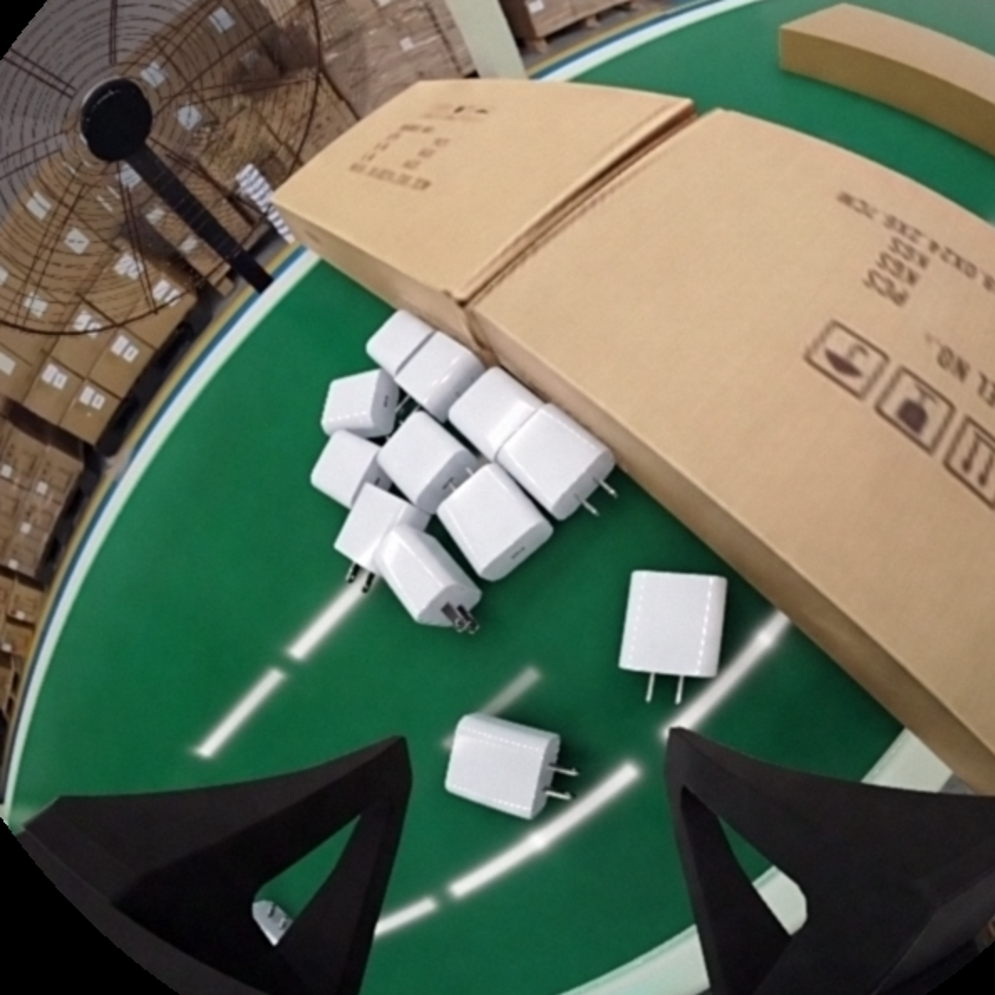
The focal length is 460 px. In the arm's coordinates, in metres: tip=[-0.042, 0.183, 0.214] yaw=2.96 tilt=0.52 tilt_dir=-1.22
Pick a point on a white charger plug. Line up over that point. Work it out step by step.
White charger plug: pixel (657, 637)
Going straight down, the gripper lands at: (618, 698)
Error right in the picture ~ 0.020 m
Error up in the picture ~ 0.029 m
Picture right, in the arm's axes = (cos(yaw), sin(yaw)) = (cos(2.96), sin(2.96)) = (-0.984, 0.181)
Picture up, in the arm's axes = (-sin(yaw), cos(yaw)) = (-0.181, -0.984)
Move = error right * picture right + error up * picture up = 0.020 * (-0.984, 0.181) + 0.029 * (-0.181, -0.984) = (-0.025, -0.025) m
Target = tip + move = (-0.042, 0.183) + (-0.025, -0.025) = (-0.067, 0.158) m
Length of the move = sqrt((-0.025)**2 + (-0.025)**2) = 0.035 m
Lined up before the move (within 0.02 m)? 0.035 >= 0.02, so no
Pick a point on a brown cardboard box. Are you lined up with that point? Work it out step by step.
Brown cardboard box: pixel (915, 367)
Going straight down, the gripper lands at: (618, 698)
Error right in the picture ~ 0.144 m
Error up in the picture ~ 0.119 m
Picture right, in the arm's axes = (cos(yaw), sin(yaw)) = (cos(2.96), sin(2.96)) = (-0.984, 0.181)
Picture up, in the arm's axes = (-sin(yaw), cos(yaw)) = (-0.181, -0.984)
Move = error right * picture right + error up * picture up = 0.144 * (-0.984, 0.181) + 0.119 * (-0.181, -0.984) = (-0.163, -0.091) m
Target = tip + move = (-0.042, 0.183) + (-0.163, -0.091) = (-0.205, 0.092) m
Length of the move = sqrt((-0.163)**2 + (-0.091)**2) = 0.187 m
Lined up (within 0.02 m)? 0.187 >= 0.02, so no
